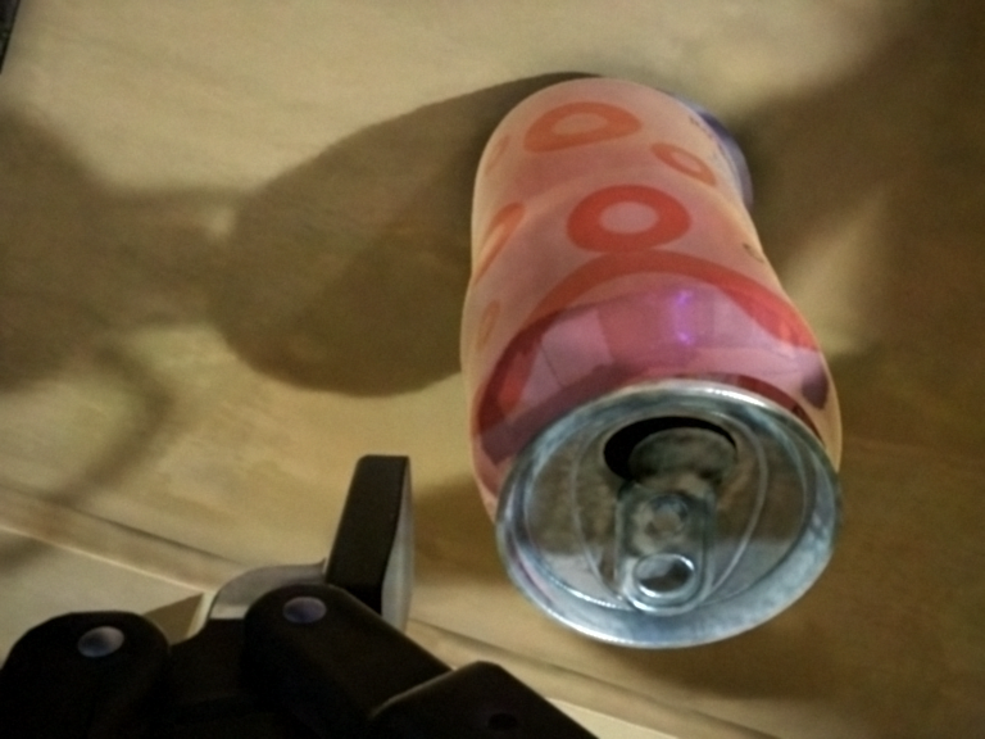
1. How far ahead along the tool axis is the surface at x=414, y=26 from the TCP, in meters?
0.113 m.
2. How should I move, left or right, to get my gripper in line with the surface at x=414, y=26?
Left.
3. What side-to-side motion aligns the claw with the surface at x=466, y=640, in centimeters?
4.4 cm left.
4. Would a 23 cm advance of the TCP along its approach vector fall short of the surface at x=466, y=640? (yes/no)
No.
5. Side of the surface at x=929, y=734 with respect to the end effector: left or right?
Right.
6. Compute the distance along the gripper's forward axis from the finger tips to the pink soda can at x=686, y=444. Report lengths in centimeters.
0.6 cm.
